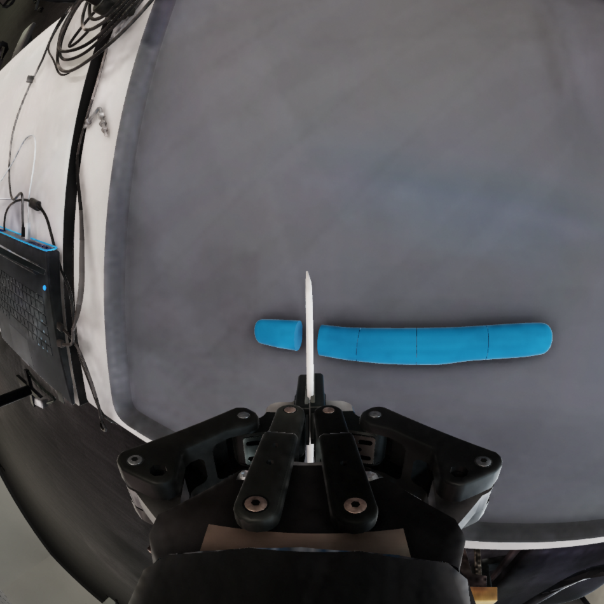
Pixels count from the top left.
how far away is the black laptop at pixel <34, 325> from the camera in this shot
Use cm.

44.5 centimetres.

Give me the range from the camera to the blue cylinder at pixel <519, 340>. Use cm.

20.8 centimetres.

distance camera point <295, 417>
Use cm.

12.2 centimetres.

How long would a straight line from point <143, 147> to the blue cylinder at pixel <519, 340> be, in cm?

42.9 centimetres.

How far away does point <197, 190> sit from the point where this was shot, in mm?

300 millimetres.

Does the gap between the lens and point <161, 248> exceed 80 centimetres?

No.

